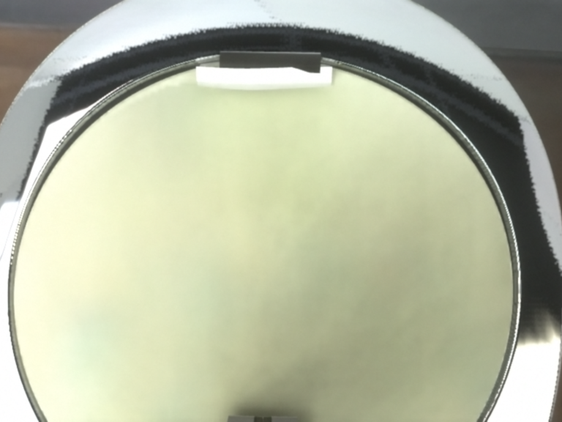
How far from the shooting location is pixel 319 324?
0.496 feet

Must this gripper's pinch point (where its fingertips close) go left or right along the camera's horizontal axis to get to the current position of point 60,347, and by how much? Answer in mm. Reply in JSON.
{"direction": "left", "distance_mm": 40}

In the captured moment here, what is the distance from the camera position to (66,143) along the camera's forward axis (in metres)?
0.15

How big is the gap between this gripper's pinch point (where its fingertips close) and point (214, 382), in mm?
20

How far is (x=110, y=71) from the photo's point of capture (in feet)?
0.48

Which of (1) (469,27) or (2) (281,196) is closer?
(2) (281,196)

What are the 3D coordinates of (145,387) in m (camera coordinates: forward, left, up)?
(0.152, 0.027, -0.035)

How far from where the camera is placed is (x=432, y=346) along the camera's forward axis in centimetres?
15.2

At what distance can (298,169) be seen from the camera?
149mm

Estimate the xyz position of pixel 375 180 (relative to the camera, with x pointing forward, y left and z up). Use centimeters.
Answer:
(14.9, -1.8, 0.6)

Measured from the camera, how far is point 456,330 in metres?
0.15

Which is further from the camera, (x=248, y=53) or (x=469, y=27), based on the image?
(x=469, y=27)

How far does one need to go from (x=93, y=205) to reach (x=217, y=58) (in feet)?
0.12

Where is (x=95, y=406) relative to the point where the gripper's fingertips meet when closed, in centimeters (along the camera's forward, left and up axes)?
(0.7, 3.3, 1.2)

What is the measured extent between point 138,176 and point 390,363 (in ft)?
0.20

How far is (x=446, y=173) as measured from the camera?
14.9 centimetres

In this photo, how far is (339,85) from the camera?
0.485ft

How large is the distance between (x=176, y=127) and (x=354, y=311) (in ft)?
0.16

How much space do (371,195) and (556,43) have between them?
0.42m

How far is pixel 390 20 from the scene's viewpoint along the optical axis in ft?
0.48

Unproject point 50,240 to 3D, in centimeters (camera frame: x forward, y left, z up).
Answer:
(14.9, 4.5, -0.6)

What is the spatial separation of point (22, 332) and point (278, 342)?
2.00 inches
